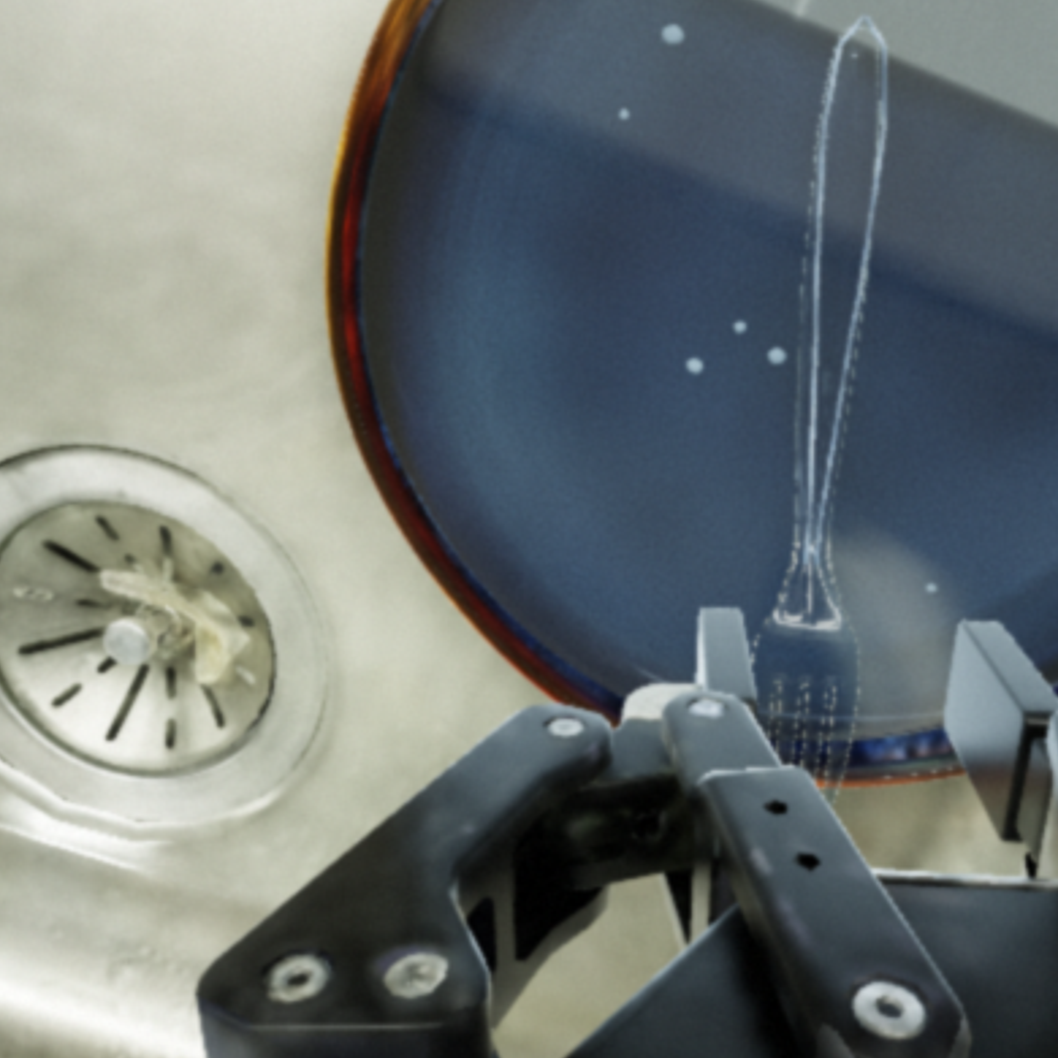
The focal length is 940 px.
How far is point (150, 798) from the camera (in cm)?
28.8
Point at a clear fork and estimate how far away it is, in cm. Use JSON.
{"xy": [817, 652], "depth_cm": 21.5}
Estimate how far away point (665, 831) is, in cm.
12.3
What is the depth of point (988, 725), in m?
0.15
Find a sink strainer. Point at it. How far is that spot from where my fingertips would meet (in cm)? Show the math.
Where the fingertips would meet: at (841, 665), depth ≈ 17.1 cm
Sink strainer: at (161, 676), depth ≈ 29.1 cm
Ahead = object depth − fingertip depth = 29.1 − 17.1 = 12.0 cm
Right of the fingertips ≈ -18.7 cm
Down from the fingertips ≈ 1.4 cm
Distance = √(ahead² + right² + down²) = √(12.0² + (-18.7)² + 1.4²) = 22.3 cm
